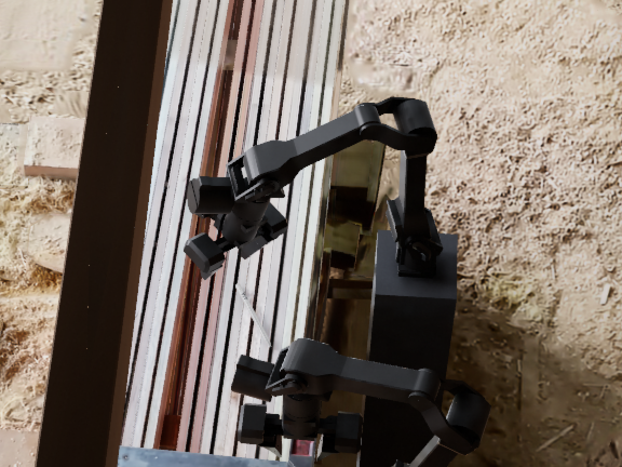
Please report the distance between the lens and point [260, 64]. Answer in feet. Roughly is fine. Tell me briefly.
Looking through the camera, point [260, 64] is about 14 feet away.
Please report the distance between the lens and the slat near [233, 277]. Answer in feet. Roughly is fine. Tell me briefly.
Looking through the camera, the slat near [233, 277] is about 13 feet away.
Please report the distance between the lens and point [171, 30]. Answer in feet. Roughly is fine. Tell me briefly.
Looking through the camera, point [171, 30] is about 14 feet away.
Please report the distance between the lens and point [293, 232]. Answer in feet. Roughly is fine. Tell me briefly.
Looking through the camera, point [293, 232] is about 13 feet away.
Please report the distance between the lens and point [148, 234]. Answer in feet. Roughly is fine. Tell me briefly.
Looking through the camera, point [148, 234] is about 13 feet away.
